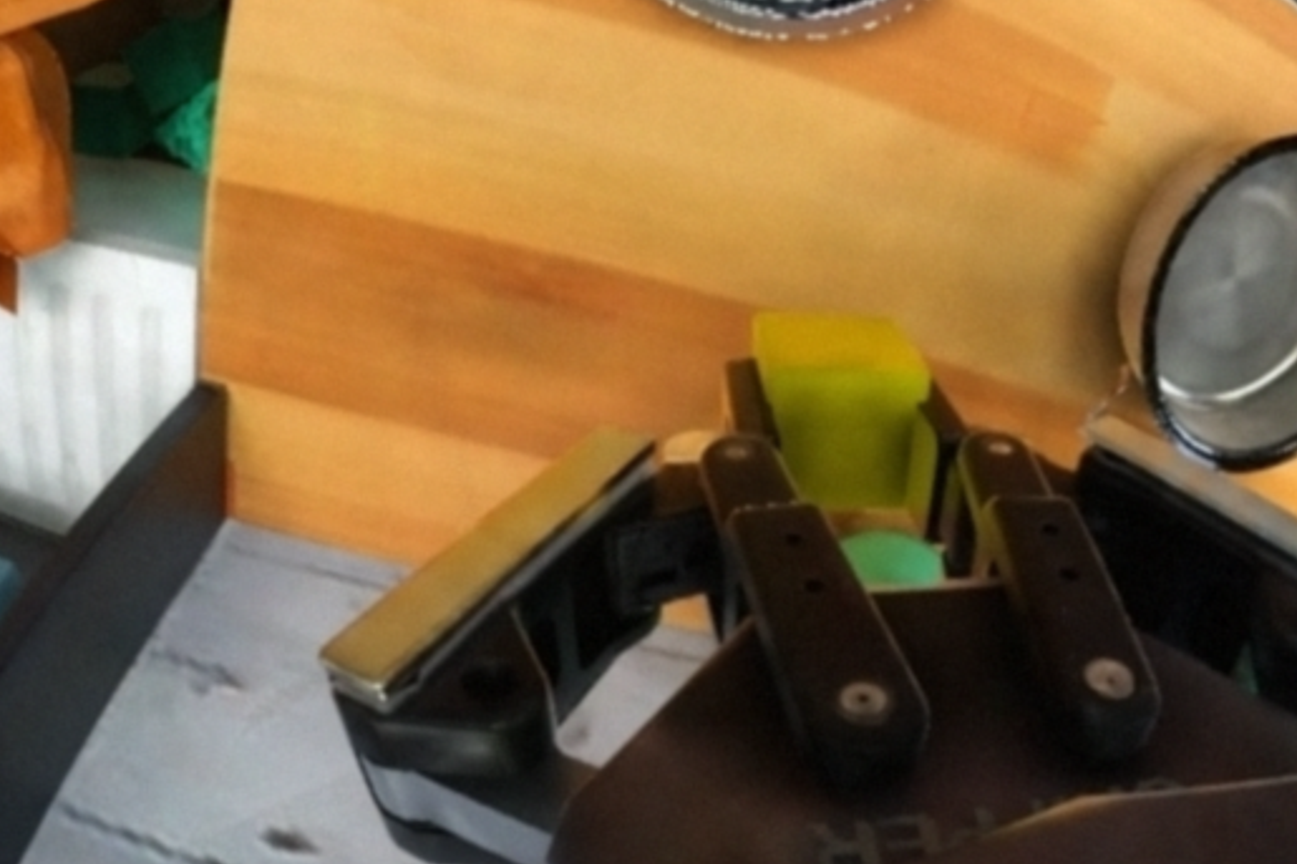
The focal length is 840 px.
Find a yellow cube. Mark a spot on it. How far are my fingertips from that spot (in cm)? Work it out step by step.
Where the fingertips would meet: at (822, 395), depth ≈ 17.0 cm
Yellow cube: at (829, 369), depth ≈ 14.2 cm
Ahead = object depth - fingertip depth = 14.2 - 17.0 = -2.8 cm
Right of the fingertips ≈ -0.3 cm
Down from the fingertips ≈ -0.3 cm
Total distance = sqrt(ahead^2 + right^2 + down^2) = sqrt((-2.8)^2 + (-0.3)^2 + (-0.3)^2) = 2.8 cm
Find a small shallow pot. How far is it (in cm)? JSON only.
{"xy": [1210, 308], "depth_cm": 21.4}
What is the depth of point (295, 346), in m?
0.218
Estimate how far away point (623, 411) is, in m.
0.230
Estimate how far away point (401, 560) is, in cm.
25.5
